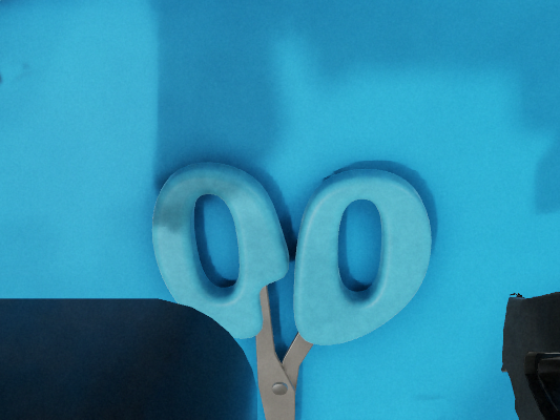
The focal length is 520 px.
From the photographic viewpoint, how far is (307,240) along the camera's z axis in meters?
0.14

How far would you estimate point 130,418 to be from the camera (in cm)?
1.8

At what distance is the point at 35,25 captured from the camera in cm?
12.2

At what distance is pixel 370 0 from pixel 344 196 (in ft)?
0.15

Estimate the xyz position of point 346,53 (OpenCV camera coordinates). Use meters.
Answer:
(0.015, -0.036, 0.121)

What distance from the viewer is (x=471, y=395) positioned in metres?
0.17

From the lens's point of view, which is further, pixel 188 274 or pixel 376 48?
pixel 188 274

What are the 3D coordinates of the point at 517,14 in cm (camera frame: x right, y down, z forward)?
(5.3, -4.4, 11.5)

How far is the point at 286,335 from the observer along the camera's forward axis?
16.1 cm

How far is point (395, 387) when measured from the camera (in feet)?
0.56

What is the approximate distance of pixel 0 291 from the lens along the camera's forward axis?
15.9 centimetres

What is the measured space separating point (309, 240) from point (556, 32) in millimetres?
76

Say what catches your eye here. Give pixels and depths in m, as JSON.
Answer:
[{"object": "blue scissors", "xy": [262, 251], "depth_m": 0.138}]

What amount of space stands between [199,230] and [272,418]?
0.07 metres

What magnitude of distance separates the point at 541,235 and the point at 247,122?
0.09m

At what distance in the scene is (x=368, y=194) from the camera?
0.423ft

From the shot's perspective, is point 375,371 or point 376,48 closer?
point 376,48

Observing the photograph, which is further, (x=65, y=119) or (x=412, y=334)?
(x=412, y=334)
